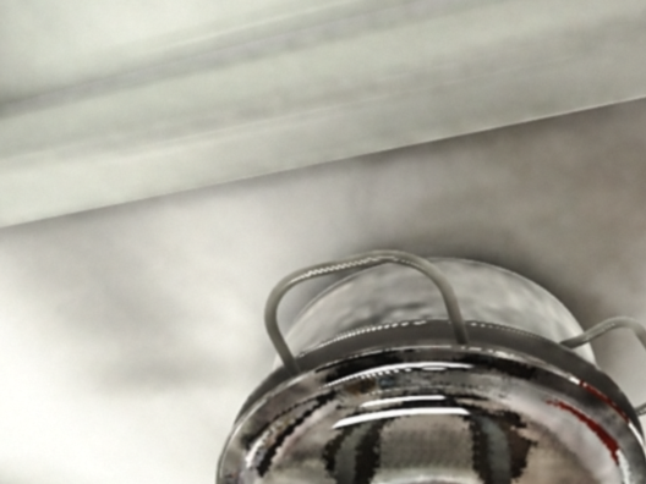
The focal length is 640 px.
Distance of the domed lid located at <472, 465> from the lens, in inches? A rough figure will do. Tell me briefly. It's about 5 inches away.
In this image, is the surface at <452, 432> over 2 inches away from the camera? yes
I want to know how far the colander located at <269, 303> is from the camera. In inches, please. A rough figure will do. Tell me briefly. About 5 inches from the camera.
Tell which is farther away: the surface at <225, 454> or the surface at <196, 260>. Tell me briefly. The surface at <196, 260> is the more distant one.
Compute the depth of the surface at <487, 335> in camera coordinates. In inches, please. A rough figure will do. Tell me briefly. About 5 inches from the camera.
